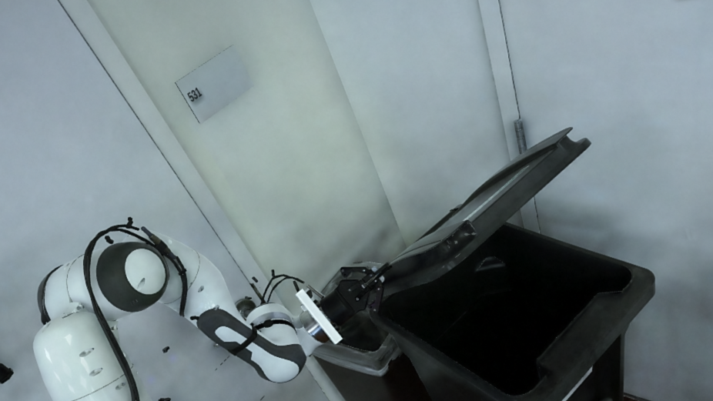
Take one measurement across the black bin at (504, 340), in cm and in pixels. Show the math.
Actual span ≈ 65.5 cm
Opposite edges: (432, 400), (655, 284)
Span in the image = √((655 − 432)² + (400 − 284)²) = 251 px
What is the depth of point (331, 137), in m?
1.677
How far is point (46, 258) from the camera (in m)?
1.117
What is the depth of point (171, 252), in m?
0.823
